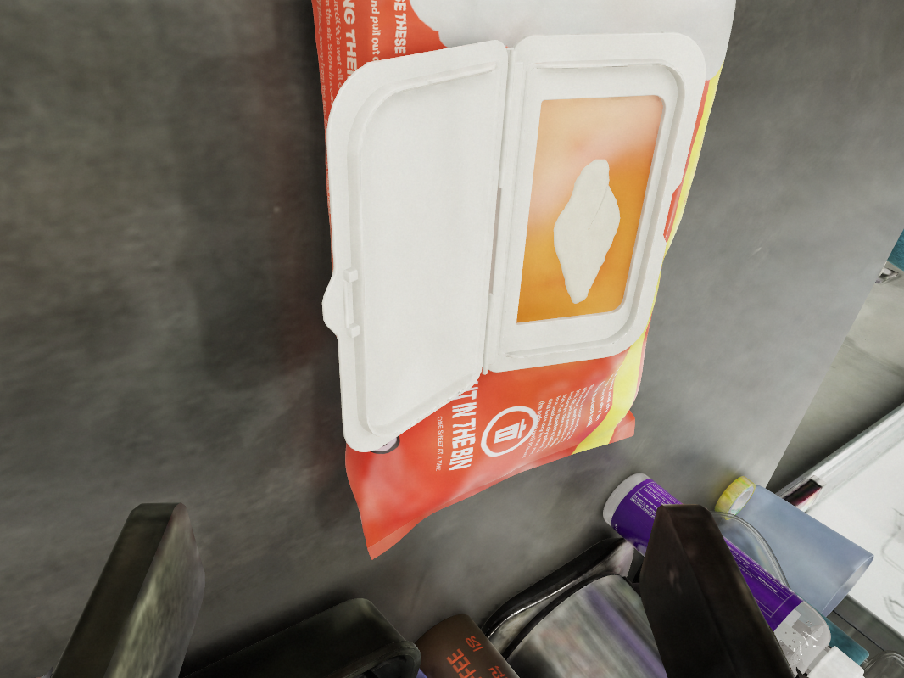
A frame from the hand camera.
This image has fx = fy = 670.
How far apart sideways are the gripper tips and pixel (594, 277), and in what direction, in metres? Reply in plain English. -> The left/right gap between the gripper fingers and pixel (594, 277) measures 0.059 metres right.
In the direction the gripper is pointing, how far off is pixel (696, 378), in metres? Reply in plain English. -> Counting only the direction the gripper points, pixel (696, 378) is ahead of the jaw tips by 0.309 metres.
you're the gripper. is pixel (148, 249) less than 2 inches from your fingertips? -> No
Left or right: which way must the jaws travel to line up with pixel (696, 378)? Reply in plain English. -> Pixel (696, 378) is positioned to the gripper's right.
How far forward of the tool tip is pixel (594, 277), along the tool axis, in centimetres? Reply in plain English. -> Counting only the direction the gripper points, pixel (594, 277) is ahead of the jaw tips by 12.2 centimetres.
